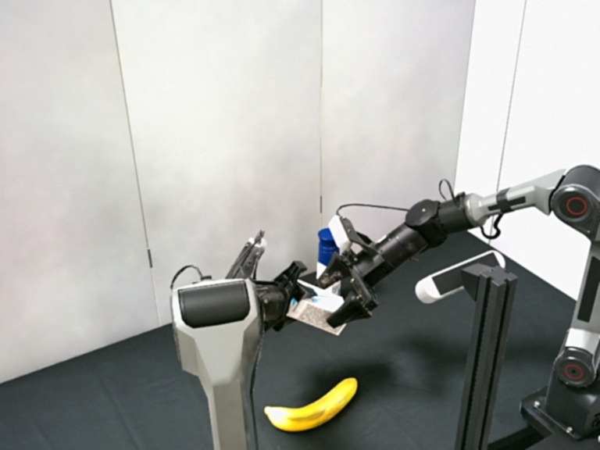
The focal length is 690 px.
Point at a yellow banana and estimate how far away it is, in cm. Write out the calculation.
Position in the image: (289, 423)
Endpoints: (272, 423), (353, 394)
Size in the image = √((353 − 272)² + (423 − 394)²) = 86 px
Real size ≈ 16.0 cm
Distance from the camera = focal length × real size / size in the image = 690 × 16.0 / 86 = 128.4 cm
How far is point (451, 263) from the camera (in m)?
1.641
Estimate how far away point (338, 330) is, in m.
1.210
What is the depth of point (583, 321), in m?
1.075
